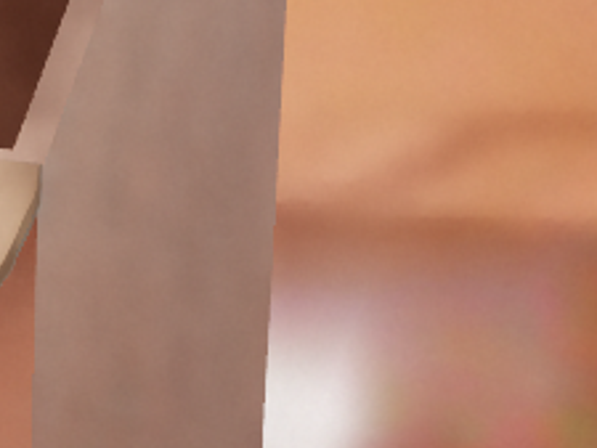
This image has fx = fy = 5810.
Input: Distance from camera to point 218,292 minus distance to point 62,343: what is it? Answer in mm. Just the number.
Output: 95
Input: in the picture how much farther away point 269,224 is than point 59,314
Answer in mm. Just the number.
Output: 133
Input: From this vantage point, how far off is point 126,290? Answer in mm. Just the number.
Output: 478
